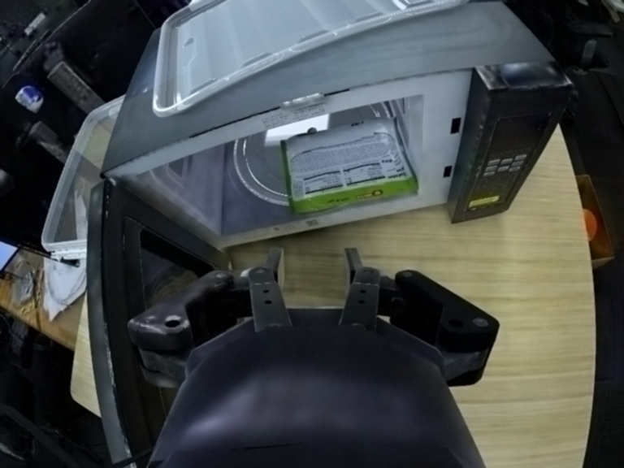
(1) Which one is more in the foreground, the green white food packet at 357,165 or point 621,257?
Solution: the green white food packet at 357,165
(2) Please determine whether point 25,96 is closer to the camera than point 603,423.
Solution: yes
(3) Give the 3D distance separating the green white food packet at 357,165 and point 552,292. (Unit: cm)
Solution: 31.3 centimetres
(4) Point 554,68 vs point 552,292: is the first one farther from the camera?
Solution: no
(5) What's the range from the camera to point 533,59, in cm?
Solution: 18.1 centimetres
(6) Give me the depth of point 29,168. (Unit: cm)
Solution: 50.3 centimetres
